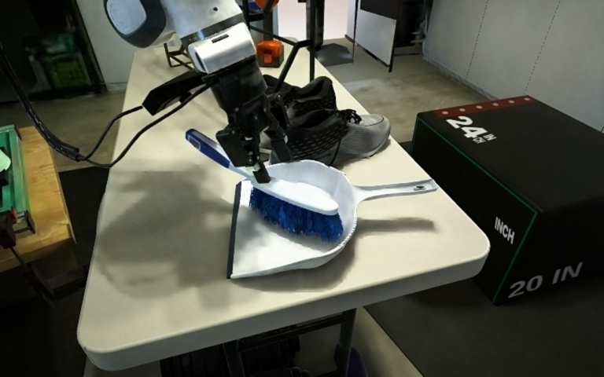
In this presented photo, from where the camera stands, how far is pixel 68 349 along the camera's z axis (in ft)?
4.405

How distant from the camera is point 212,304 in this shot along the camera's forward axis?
1.638 ft

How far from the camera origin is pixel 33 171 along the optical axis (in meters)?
0.991

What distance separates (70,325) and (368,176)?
1.345 metres

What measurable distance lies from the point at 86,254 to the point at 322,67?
1.357 m

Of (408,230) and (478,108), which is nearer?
(408,230)

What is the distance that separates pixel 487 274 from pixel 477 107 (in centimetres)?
78.8

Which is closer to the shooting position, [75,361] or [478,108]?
[75,361]

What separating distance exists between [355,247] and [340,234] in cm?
3.2

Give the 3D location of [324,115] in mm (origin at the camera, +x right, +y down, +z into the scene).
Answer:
(46, -149, 761)

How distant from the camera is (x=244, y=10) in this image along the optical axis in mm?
731

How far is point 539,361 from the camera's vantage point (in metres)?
1.298

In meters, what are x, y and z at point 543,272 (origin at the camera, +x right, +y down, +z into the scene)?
(0.927, 0.324, 1.423)

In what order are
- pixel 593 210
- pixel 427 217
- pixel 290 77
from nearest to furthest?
pixel 427 217, pixel 290 77, pixel 593 210

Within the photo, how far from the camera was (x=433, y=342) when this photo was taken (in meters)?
1.355

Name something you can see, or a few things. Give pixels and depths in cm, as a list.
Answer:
- black wire rack [276, 89]: 87.4 cm
- white hand broom [296, 199]: 56.3 cm

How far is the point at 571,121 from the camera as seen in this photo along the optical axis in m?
1.650

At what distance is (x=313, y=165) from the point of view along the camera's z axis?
2.269 ft
